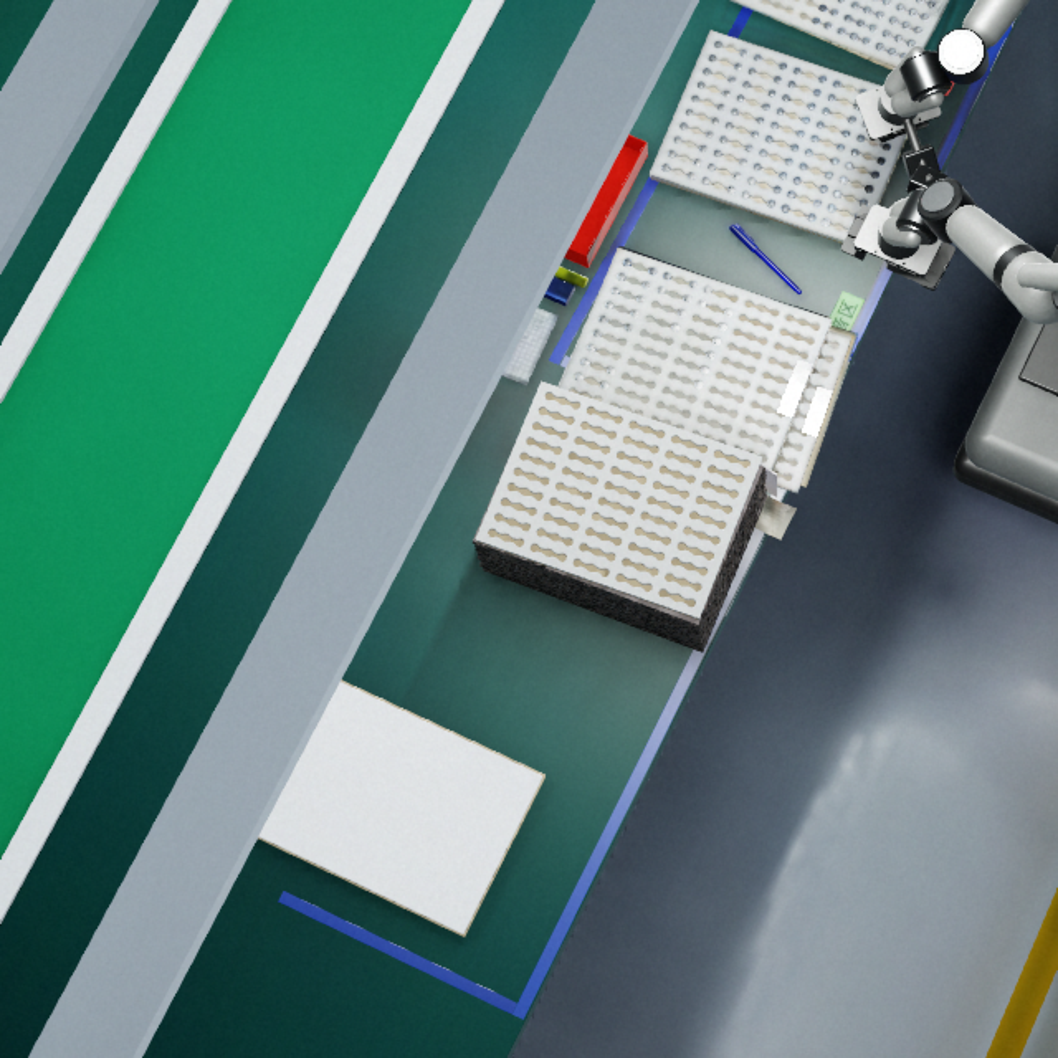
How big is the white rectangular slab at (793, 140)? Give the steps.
Physical span: about 31.4 cm
Opposite edges: (679, 101), (890, 174)
Span in pixels = sqrt((890 - 679)^2 + (174 - 101)^2) = 223 px
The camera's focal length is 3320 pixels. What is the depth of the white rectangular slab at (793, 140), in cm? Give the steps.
Depth = focal length * physical span / span in pixels = 3320 * 31.4 / 223 = 467.5 cm
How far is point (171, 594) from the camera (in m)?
4.47
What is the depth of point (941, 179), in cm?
414.9
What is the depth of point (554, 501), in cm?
431.9
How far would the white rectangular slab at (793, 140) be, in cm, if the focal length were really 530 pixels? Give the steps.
Depth = focal length * physical span / span in pixels = 530 * 31.4 / 223 = 74.6 cm
